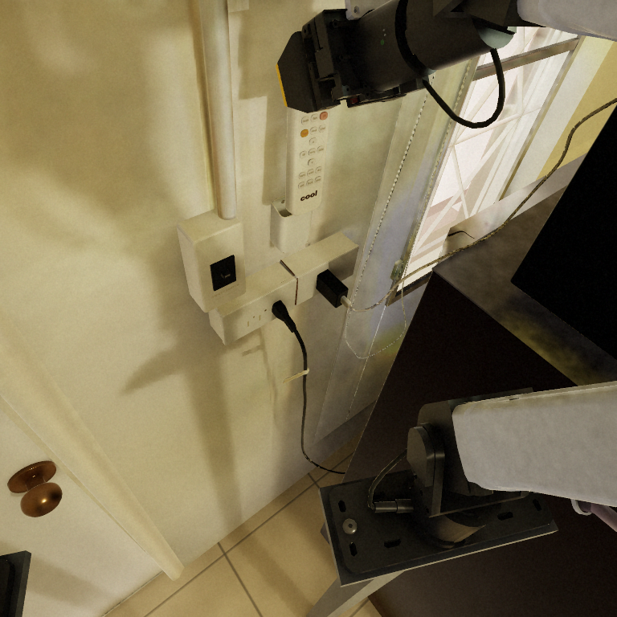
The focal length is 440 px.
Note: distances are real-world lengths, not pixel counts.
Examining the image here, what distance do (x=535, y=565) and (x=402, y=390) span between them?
0.998ft

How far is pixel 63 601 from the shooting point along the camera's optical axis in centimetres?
108.4

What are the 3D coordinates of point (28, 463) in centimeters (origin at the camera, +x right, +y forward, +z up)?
(-41.7, 64.9, -23.1)

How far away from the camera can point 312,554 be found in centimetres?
151.9

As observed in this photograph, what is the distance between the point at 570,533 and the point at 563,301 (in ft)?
1.02

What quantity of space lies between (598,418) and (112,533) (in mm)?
1102

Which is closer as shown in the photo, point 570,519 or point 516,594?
point 570,519

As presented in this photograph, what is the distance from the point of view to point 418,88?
335mm

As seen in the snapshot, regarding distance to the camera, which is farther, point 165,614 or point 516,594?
point 165,614

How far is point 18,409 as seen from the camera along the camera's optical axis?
0.50 m

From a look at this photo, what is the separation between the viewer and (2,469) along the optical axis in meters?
0.62

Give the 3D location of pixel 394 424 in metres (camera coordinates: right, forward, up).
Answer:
(0.152, 0.766, -0.204)

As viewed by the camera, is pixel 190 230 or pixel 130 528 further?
pixel 130 528

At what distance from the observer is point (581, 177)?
37.8 cm

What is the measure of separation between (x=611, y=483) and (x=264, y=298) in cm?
47.4

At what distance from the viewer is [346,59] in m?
0.34

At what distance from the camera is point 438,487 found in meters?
0.32
